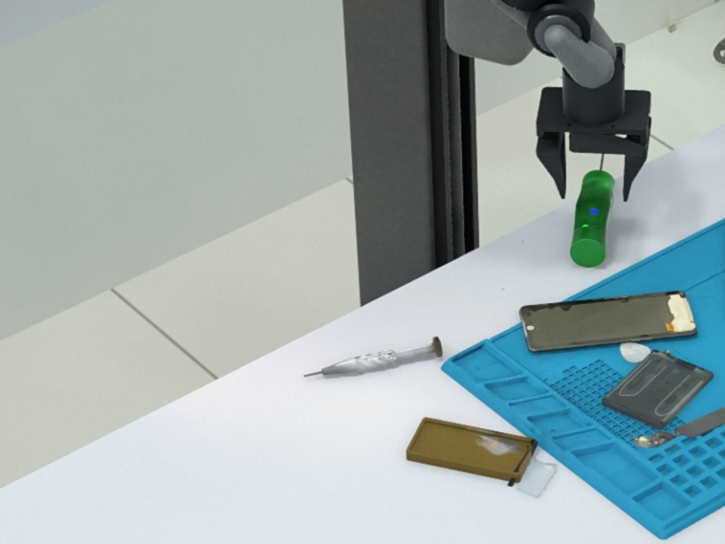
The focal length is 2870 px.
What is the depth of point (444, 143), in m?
3.157
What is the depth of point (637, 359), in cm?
258.6
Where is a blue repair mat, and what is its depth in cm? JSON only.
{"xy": [546, 390], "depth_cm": 255.3}
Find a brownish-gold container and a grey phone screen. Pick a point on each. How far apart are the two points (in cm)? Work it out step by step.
Brownish-gold container: pixel (473, 447), depth ~ 249.6 cm
Grey phone screen: pixel (561, 322), depth ~ 262.9 cm
Gap in the image plane ~ 13.5 cm
Depth gap = 262.9 - 249.6 = 13.3 cm
Distance = sqrt(gap in the image plane**2 + depth gap**2) = sqrt(13.5**2 + 13.3**2) = 19.0 cm
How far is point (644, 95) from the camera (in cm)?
266.7
